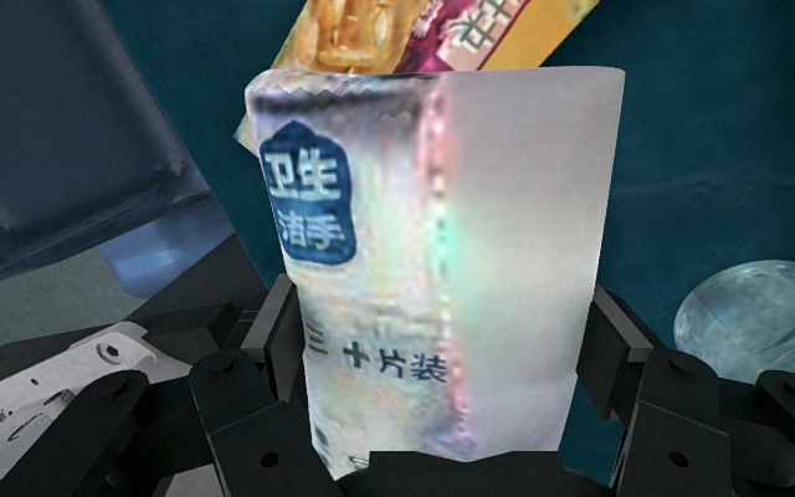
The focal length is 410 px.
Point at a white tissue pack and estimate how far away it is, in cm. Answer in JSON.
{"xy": [476, 290], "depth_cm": 9.5}
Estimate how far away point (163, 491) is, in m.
0.082
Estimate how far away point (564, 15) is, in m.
0.126
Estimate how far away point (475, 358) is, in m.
0.104
